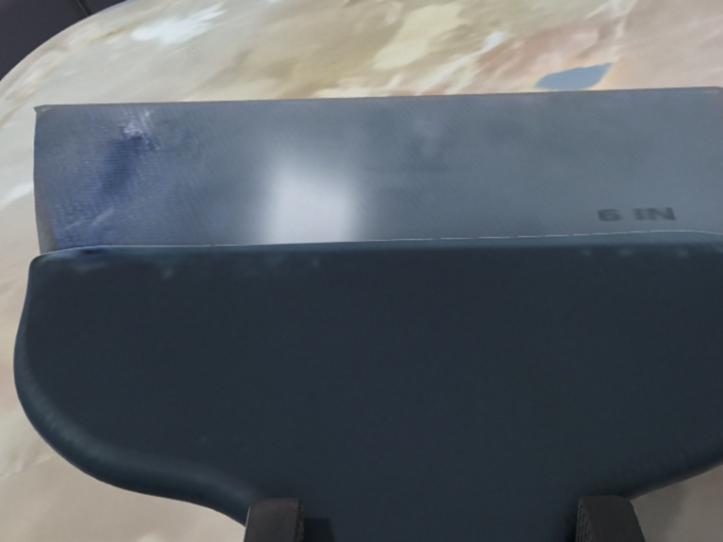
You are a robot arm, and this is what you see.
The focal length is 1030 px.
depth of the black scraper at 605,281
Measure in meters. 0.199 meters.
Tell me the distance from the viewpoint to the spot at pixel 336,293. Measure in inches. 7.8 inches.
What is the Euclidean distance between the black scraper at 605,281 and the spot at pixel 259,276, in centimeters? 6.8 centimeters.
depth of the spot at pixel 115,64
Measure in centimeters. 52.2 centimeters.
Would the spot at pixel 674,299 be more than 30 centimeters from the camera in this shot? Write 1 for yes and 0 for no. 0
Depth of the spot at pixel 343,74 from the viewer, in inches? 16.5 inches.
